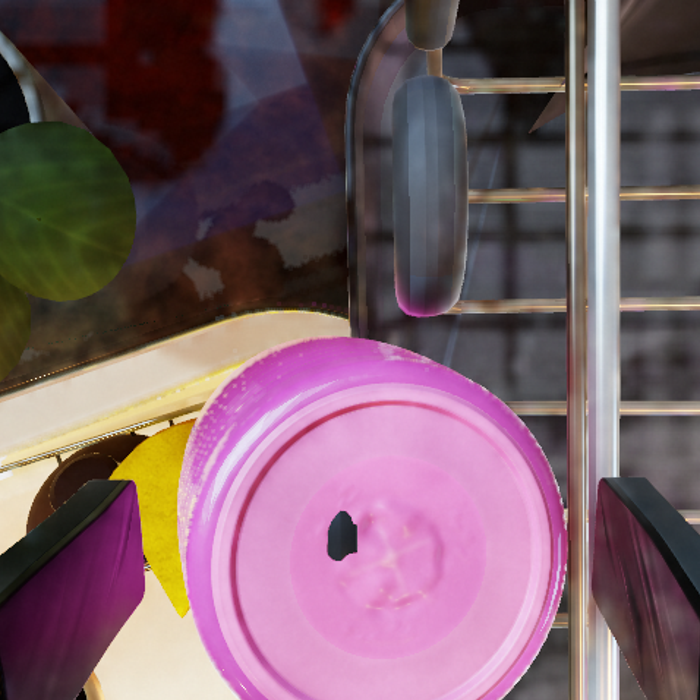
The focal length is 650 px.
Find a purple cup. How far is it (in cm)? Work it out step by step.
Location: (454, 470)
Endpoints: (177, 519), (565, 519)
Size in the image = 565 - 177 = 388 px
True size ≈ 5.8 cm
Depth = focal length * true size / size in the image = 650 * 5.8 / 388 = 9.7 cm
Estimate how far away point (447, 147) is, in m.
0.09
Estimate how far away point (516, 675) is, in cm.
9.7
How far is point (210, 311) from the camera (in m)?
0.23
